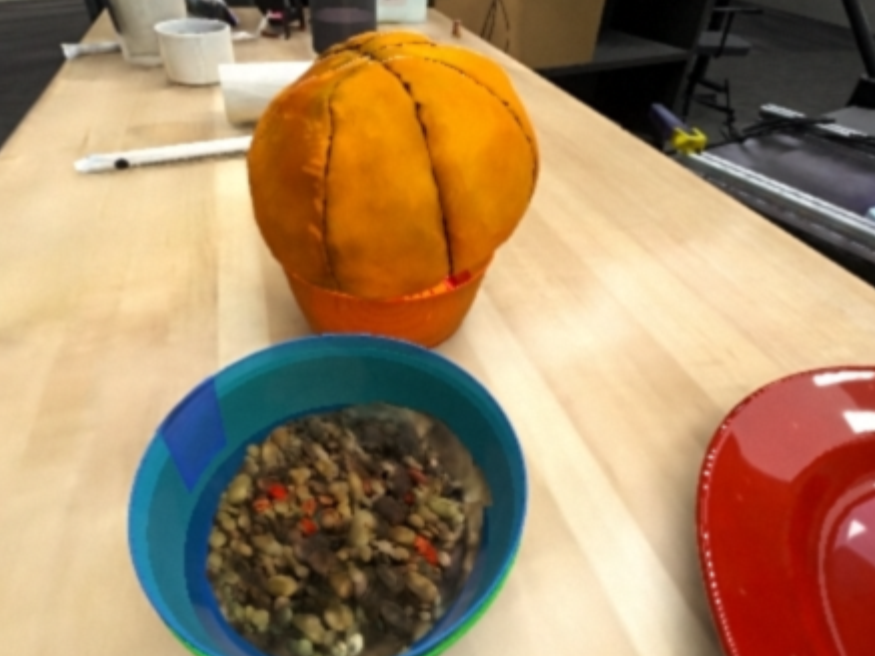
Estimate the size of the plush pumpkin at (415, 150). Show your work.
Physical span ≈ 12.6 cm
Endpoints: (258, 229), (520, 98)
Span in the image = sqrt((520 - 258)^2 + (229 - 98)^2) = 293 px
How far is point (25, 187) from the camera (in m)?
0.412
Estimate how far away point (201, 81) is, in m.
0.609
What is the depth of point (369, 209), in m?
0.206
